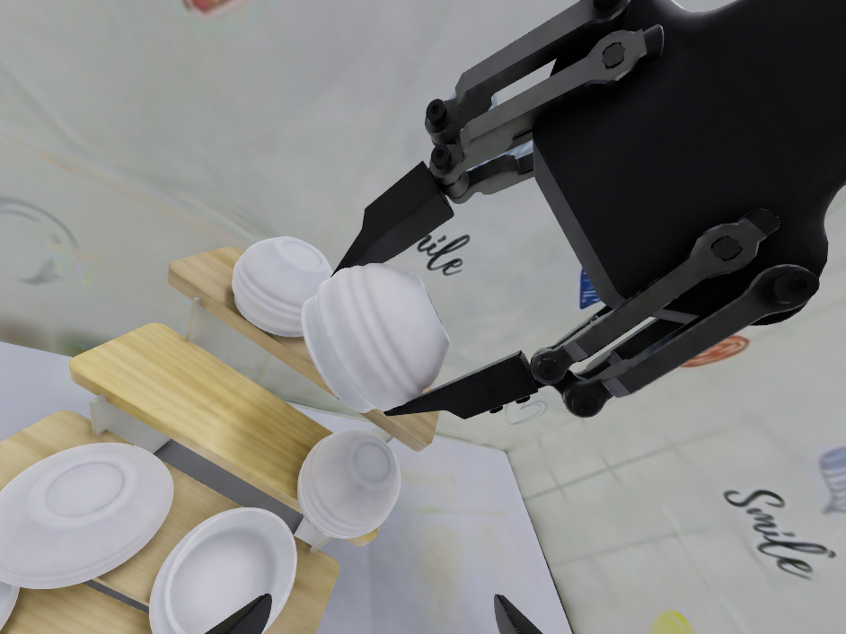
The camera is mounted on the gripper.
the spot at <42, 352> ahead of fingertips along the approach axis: 15.9 cm
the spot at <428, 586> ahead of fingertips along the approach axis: 24.4 cm
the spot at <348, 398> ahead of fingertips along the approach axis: 0.7 cm
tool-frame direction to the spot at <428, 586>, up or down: down
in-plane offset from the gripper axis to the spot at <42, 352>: left: 32.5 cm and up: 9.8 cm
